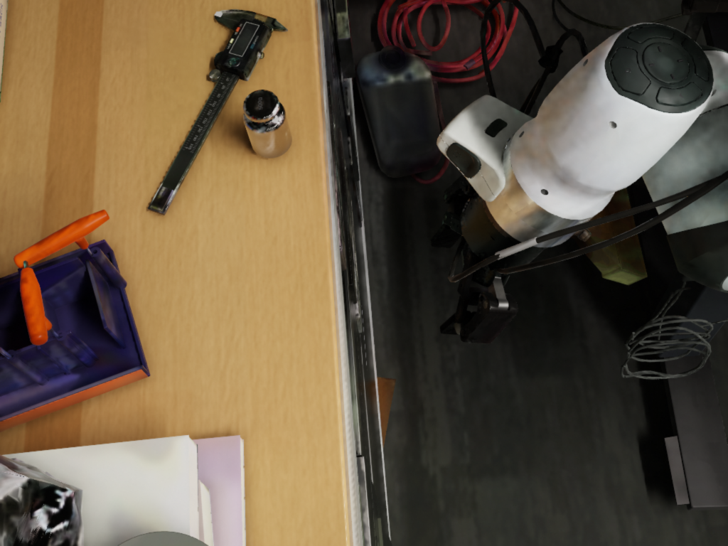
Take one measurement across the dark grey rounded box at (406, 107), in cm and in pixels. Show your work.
Physical span ~ 14.8 cm
Edge pixels: (366, 119), (435, 100)
Span in the image = sqrt((435 - 366)**2 + (119 - 100)**2) = 72 px
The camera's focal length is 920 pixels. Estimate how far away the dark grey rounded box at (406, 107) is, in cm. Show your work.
Depth = focal length * physical span / span in the image = 920 * 14.8 / 72 = 189.1 cm
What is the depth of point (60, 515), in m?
0.618
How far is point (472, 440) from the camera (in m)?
1.668
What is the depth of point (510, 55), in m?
2.014
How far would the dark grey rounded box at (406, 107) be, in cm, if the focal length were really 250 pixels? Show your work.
Depth = focal length * physical span / span in the image = 250 * 14.8 / 72 = 51.4 cm
